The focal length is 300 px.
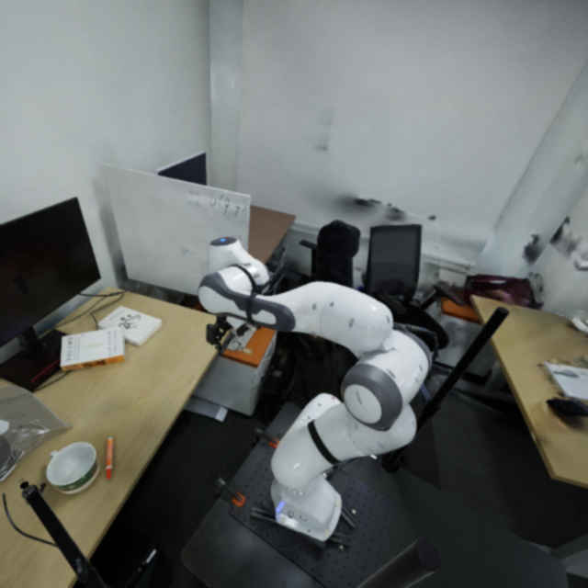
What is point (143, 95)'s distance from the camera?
5.382 feet

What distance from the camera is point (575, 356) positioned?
1.681m

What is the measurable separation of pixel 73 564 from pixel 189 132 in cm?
230.9

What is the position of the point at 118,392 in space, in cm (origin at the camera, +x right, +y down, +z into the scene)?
(-67.5, 38.1, 116.5)

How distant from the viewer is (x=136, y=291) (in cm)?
202.4

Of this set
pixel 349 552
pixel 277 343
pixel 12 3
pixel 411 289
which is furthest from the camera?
pixel 277 343

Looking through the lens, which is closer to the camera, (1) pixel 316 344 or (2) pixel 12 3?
(2) pixel 12 3

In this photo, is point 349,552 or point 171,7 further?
point 171,7

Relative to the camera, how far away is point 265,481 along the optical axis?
100.6 centimetres

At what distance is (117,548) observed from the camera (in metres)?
1.089

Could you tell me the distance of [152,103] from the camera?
67.57 inches

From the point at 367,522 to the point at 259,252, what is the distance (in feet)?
5.037

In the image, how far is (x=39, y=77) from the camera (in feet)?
3.694

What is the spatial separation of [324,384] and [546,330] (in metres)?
1.473

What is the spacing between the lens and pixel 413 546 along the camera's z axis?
0.998ft

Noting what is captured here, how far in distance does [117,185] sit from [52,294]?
600mm

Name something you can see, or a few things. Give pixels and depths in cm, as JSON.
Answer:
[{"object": "white book", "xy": [142, 325], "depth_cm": 141.5}]

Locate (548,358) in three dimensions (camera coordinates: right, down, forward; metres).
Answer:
(1.370, 0.349, 1.628)
